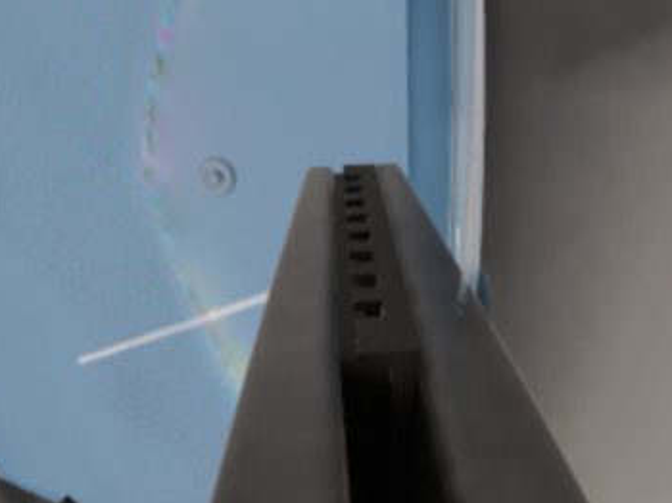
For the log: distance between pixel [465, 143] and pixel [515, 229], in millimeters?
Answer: 25 millimeters.
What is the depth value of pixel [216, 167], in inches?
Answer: 5.2 inches.
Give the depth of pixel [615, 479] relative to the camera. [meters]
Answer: 0.143 meters.
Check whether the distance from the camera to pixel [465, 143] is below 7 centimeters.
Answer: No.
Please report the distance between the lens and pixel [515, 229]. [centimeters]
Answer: 12.3 centimeters.
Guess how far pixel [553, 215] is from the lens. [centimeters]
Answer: 12.0 centimeters.
